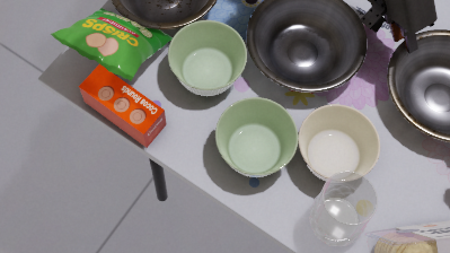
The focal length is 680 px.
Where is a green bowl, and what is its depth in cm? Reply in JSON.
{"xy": [213, 53], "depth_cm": 108.6}
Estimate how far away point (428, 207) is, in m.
0.97
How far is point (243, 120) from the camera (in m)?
1.01
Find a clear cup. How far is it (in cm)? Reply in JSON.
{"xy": [336, 200], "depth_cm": 95.9}
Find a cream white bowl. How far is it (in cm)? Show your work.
Pixel: (342, 140)
Endpoints: (298, 145), (378, 136)
Size in the image = sqrt((378 - 298)**2 + (145 - 136)**2) = 81 px
Actual size ~ 11.3 cm
Distance = focal length * actual size / size in the image = 680 * 11.3 / 81 = 94.9 cm
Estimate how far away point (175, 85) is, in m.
1.07
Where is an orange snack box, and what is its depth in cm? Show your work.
Pixel: (150, 122)
Endpoints: (86, 77), (159, 132)
Size in the image = sqrt((159 - 86)**2 + (132 - 77)**2) = 91 px
Actual size ~ 13.6 cm
Distance = focal length * actual size / size in the image = 680 * 13.6 / 91 = 101.6 cm
